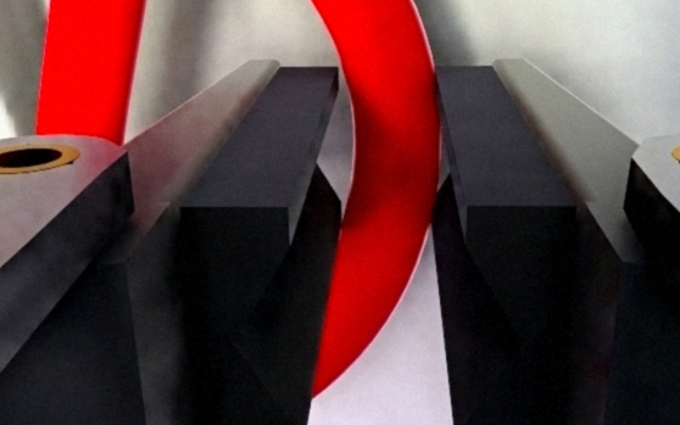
Depth comparison of the point at (173, 160) and the point at (127, 3): the farther is the point at (127, 3).
Between the point at (373, 257) and the point at (589, 118), the object deeper in the scene is the point at (373, 257).
The point at (305, 317) has a depth from the camera of 7.7 cm.
